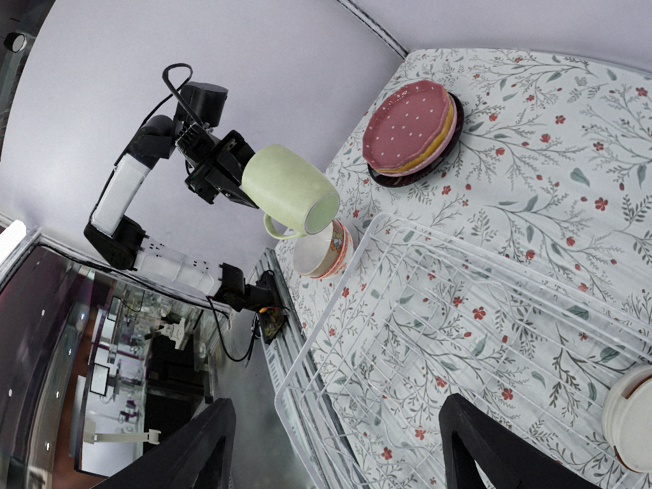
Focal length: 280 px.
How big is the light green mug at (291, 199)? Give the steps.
True span ≈ 12.0 cm
Opposite edges: (250, 158), (322, 230)
Span in the image = √((322 - 250)² + (230 - 158)²) = 102 px
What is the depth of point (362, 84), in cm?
71.5
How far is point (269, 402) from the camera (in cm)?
55.6
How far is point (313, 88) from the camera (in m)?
0.68
